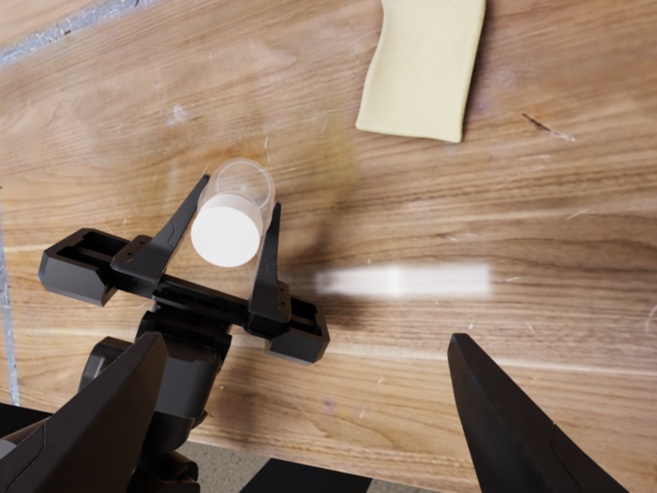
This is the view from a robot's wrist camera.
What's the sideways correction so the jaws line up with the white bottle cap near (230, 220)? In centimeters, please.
4.6 centimetres to the left.
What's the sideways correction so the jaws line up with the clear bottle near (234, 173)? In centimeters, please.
5.1 centimetres to the left.
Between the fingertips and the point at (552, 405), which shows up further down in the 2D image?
The point at (552, 405).
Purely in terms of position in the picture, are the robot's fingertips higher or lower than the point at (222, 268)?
Lower.
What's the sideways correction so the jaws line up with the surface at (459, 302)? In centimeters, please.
10.6 centimetres to the right.
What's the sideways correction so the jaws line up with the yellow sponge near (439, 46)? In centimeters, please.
8.6 centimetres to the right.
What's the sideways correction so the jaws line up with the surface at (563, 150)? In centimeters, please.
16.5 centimetres to the right.
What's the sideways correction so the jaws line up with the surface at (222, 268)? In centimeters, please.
9.9 centimetres to the left.
